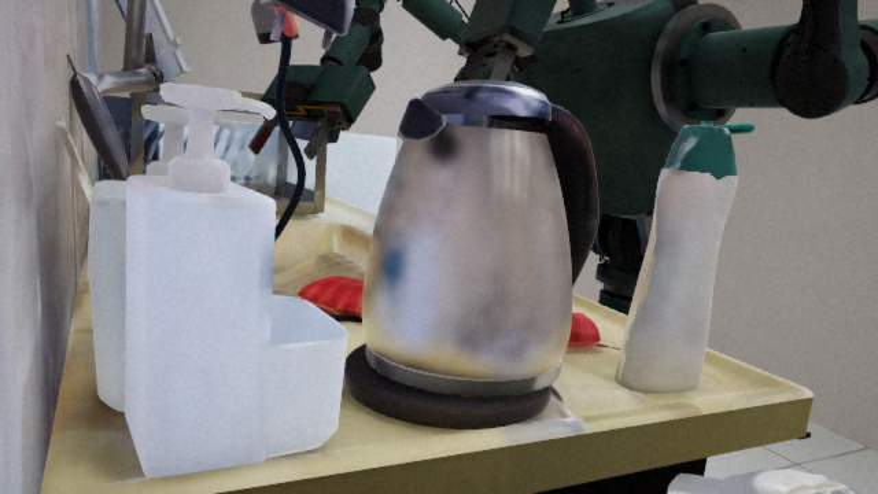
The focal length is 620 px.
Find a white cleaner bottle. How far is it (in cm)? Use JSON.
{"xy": [679, 327], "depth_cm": 47.3}
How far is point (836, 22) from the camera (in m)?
0.57
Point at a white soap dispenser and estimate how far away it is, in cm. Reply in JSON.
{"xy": [233, 379], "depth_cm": 29.4}
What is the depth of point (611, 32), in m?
0.81
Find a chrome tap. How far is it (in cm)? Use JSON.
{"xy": [129, 81], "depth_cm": 67.9}
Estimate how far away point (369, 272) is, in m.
0.43
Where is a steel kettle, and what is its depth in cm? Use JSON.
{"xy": [476, 173], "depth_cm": 38.9}
